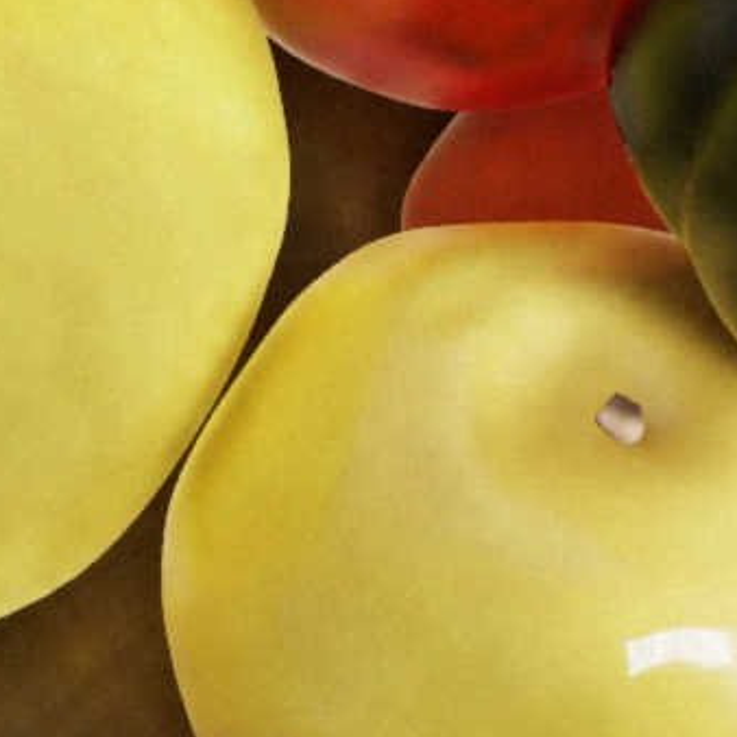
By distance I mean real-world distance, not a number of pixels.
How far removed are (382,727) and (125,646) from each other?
2.70 inches

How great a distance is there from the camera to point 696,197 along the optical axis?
0.153 metres

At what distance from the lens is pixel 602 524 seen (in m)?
0.158

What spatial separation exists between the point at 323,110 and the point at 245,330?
0.065 m

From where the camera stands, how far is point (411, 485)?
159 mm

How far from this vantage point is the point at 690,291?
0.176 meters

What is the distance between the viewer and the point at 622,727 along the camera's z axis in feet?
0.515

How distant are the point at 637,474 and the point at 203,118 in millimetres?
52

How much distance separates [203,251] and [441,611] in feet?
0.134

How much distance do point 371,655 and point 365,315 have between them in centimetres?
3.3

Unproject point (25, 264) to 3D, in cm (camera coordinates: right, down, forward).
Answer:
(-3.0, -0.9, 15.9)

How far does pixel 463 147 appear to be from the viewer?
0.213 meters

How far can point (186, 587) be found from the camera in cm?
17.8

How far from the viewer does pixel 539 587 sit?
0.155 metres

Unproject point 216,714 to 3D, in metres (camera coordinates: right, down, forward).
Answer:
(-0.015, 0.034, 0.178)

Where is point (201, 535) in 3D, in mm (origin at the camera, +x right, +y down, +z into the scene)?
(-16, 16, 175)

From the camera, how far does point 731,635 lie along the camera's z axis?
0.158m
